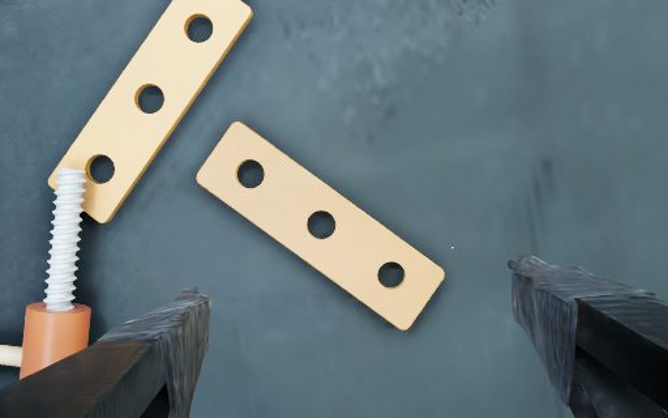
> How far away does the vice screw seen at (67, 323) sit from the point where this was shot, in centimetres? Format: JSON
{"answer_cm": 27.0}
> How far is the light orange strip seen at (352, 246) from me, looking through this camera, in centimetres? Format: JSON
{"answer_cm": 28.5}
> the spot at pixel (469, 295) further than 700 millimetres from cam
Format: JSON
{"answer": false}
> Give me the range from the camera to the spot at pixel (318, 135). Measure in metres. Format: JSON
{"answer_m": 0.290}
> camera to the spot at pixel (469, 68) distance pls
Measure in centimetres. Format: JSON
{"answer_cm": 28.9}
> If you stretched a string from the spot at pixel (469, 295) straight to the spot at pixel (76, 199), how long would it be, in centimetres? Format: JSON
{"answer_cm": 16.7}
